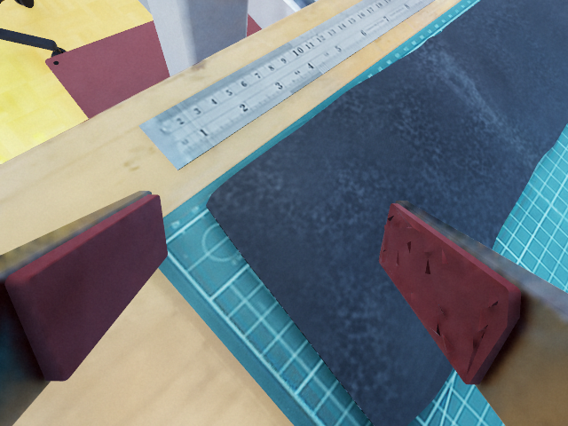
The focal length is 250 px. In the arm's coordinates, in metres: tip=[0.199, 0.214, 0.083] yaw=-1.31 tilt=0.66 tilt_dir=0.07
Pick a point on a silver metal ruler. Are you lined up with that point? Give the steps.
Silver metal ruler: at (243, 100)
Going straight down, the gripper lands at: (263, 243)
Error right in the image ≈ -0.014 m
Error up in the image ≈ 0.075 m
Image right, in the arm's axes = (cos(yaw), sin(yaw)) = (cos(-1.31), sin(-1.31)) = (0.258, -0.966)
Image up, in the arm's axes = (-sin(yaw), cos(yaw)) = (0.966, 0.258)
Move = error right × image right + error up × image up = -0.014 × (0.258, -0.966) + 0.075 × (0.966, 0.258) = (0.069, 0.033) m
Target = tip + move = (0.199, 0.214) + (0.069, 0.033) = (0.268, 0.247) m
Distance to move = √(0.069² + 0.033²) = 0.076 m
Lined up (within 0.02 m)? 0.076 ≥ 0.02, so no
